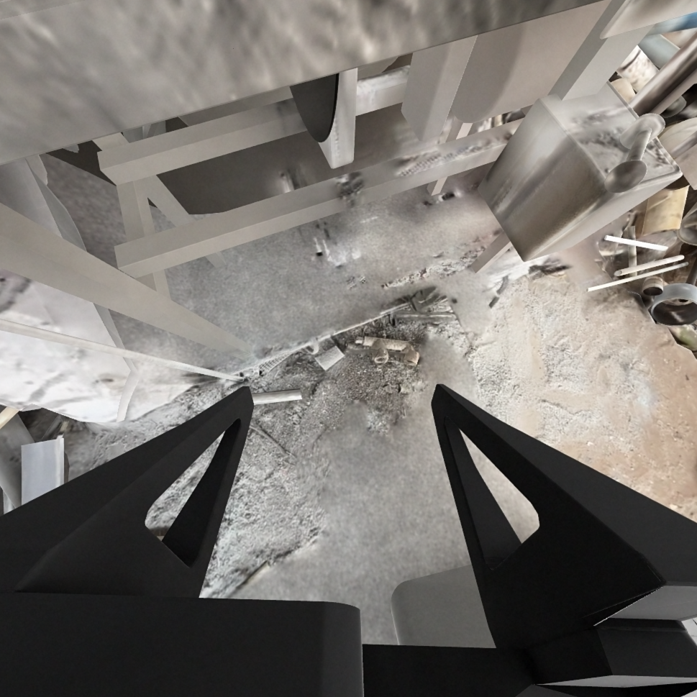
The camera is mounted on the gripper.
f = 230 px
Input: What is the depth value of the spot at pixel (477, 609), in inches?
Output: 19
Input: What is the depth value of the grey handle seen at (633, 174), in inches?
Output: 8
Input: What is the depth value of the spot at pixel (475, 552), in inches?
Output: 3
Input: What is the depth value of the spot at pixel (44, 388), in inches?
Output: 17
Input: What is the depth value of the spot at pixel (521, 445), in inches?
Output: 3
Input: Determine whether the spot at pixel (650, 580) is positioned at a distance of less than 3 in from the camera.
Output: yes
